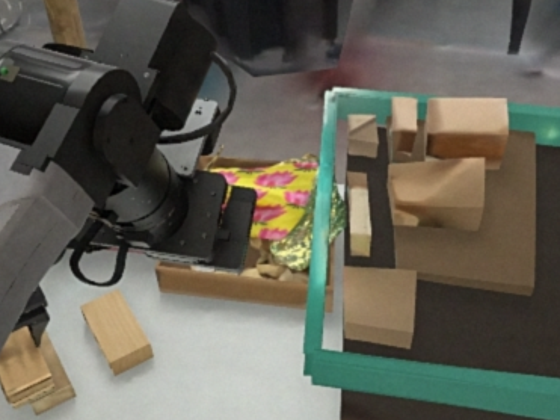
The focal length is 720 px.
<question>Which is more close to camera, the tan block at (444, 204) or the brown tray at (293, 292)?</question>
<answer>the tan block</answer>
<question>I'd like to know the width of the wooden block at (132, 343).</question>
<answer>5.3 cm</answer>
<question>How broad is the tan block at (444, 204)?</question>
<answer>10.7 cm</answer>
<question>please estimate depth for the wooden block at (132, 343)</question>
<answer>86.5 cm</answer>
